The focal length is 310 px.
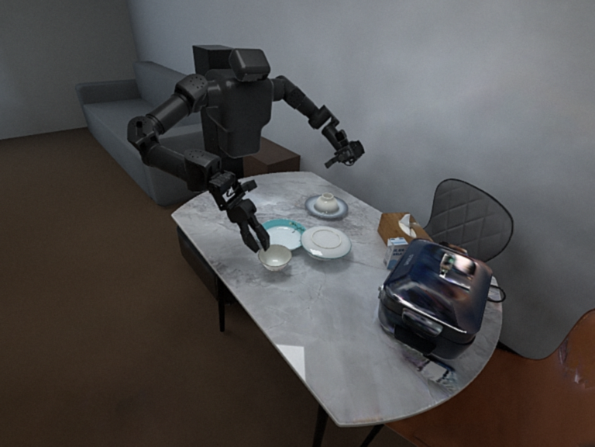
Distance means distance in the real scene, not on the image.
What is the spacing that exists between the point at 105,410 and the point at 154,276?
832 millimetres

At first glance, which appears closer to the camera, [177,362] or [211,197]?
[211,197]

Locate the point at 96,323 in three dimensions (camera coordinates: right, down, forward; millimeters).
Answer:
(-1121, 560, 1725)

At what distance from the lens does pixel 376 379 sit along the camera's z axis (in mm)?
780

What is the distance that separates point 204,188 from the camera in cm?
99.0

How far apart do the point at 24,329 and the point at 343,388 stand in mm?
1841

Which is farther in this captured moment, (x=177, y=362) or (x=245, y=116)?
(x=177, y=362)

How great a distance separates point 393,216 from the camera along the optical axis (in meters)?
1.25

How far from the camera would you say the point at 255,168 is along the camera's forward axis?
2.34m

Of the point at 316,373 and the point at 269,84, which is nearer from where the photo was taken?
the point at 316,373

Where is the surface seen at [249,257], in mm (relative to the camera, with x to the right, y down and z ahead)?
(-174, 123, 1131)

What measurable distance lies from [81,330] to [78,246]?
807 mm

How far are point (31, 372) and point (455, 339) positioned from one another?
186.8 centimetres

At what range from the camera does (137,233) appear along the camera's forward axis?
2.40 metres

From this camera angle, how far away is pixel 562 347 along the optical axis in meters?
0.95

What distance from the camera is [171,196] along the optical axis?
2.68 m

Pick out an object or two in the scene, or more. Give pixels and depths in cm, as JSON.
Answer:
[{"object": "small white bowl", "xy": [328, 204], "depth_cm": 137.6}, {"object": "cream bowl", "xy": [281, 258], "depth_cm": 109.8}, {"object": "navy cooker", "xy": [417, 275], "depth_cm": 83.2}]

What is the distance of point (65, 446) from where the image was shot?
125.2 centimetres
